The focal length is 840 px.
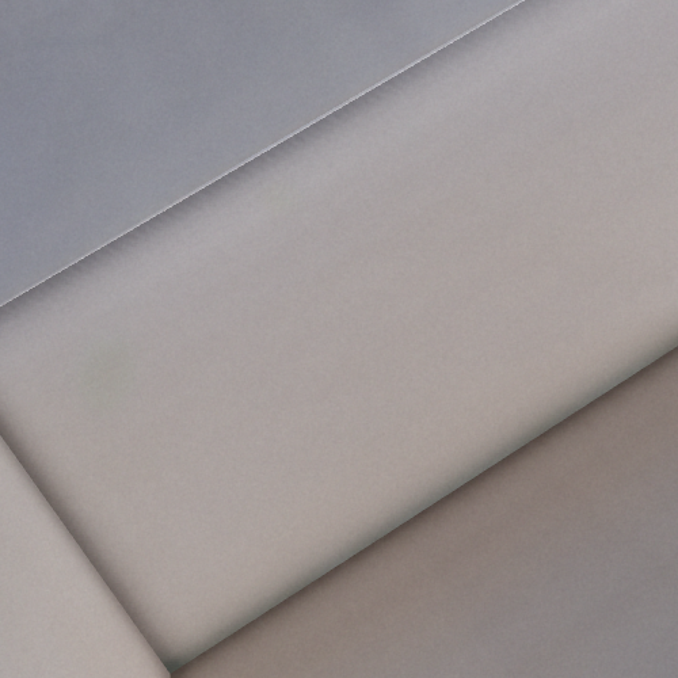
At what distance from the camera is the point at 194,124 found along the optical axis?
0.667 ft

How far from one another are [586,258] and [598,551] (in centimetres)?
9.4

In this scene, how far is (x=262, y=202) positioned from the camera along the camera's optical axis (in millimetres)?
230

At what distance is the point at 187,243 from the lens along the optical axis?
0.227 metres

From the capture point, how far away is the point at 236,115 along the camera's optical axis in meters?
0.205

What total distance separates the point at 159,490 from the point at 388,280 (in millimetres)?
88

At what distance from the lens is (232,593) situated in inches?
9.69

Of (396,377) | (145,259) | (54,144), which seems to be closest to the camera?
(54,144)

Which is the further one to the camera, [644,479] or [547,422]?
[547,422]

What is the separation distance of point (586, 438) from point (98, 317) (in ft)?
0.465

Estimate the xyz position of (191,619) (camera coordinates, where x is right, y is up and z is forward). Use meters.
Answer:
(-0.043, -0.081, 0.245)

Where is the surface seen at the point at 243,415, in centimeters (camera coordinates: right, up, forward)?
(-2.7, -2.2, 23.8)

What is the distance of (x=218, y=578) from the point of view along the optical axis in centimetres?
24.5

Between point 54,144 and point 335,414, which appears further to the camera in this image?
point 335,414

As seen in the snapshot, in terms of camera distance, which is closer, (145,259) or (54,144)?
(54,144)

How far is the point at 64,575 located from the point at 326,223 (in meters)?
0.115

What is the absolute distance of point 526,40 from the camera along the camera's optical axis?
0.239 m

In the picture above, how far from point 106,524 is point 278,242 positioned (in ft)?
0.303

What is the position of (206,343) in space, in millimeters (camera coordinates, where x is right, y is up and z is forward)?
(-37, -1, 233)

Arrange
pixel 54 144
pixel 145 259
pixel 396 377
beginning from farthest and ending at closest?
pixel 396 377, pixel 145 259, pixel 54 144

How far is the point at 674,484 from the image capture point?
0.671 ft

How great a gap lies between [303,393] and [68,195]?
8.5 cm

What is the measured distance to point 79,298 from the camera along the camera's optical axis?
8.79 inches
